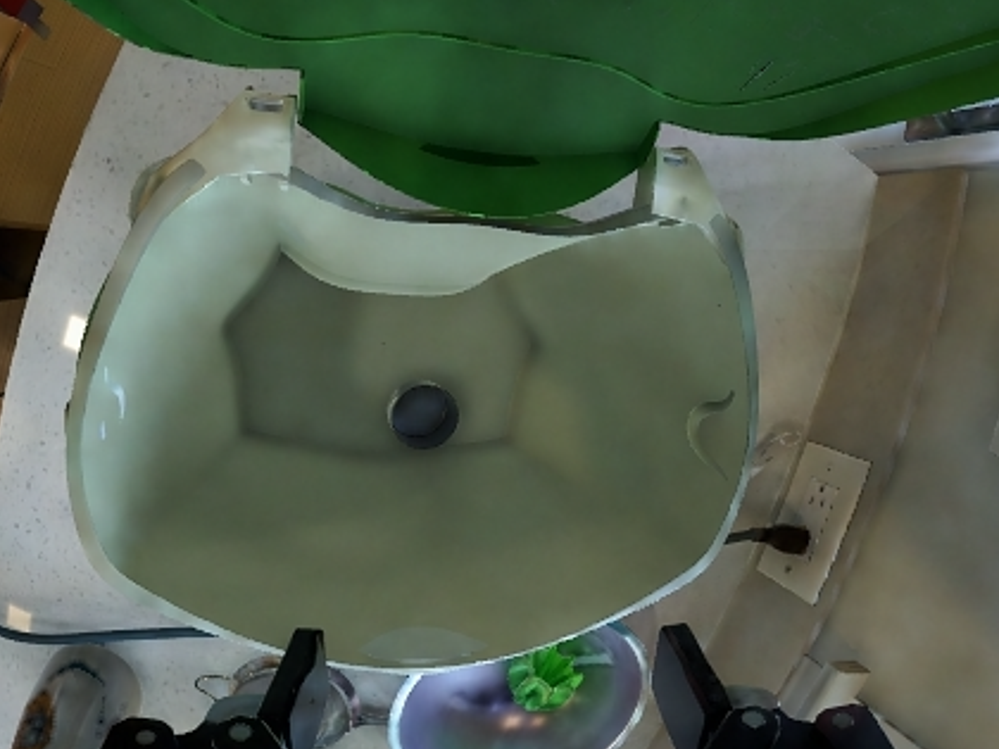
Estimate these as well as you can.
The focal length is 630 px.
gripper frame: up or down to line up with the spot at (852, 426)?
Move down.
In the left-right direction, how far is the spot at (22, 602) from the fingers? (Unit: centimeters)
34.9 cm to the left, approximately.
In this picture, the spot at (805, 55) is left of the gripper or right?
Right, that's it.
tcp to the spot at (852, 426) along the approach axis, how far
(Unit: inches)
Something like 11.8 in.
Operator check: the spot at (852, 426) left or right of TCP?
Right, no doubt.
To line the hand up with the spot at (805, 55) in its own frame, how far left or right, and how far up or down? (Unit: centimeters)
You'd move 9.2 cm to the right and 16.0 cm up.
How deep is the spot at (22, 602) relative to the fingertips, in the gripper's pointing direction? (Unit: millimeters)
Roughly 195 mm.
